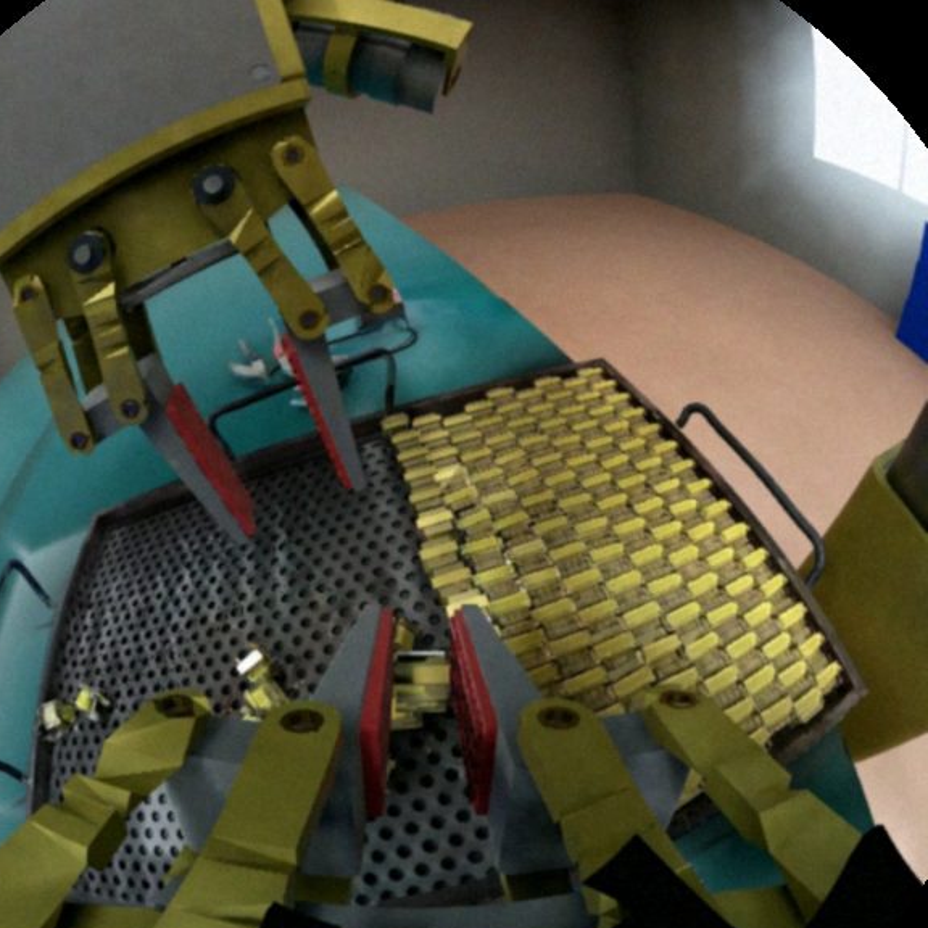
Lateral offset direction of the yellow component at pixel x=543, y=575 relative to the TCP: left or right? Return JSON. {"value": "right"}
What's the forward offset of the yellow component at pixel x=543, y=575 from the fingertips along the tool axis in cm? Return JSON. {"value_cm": 7}
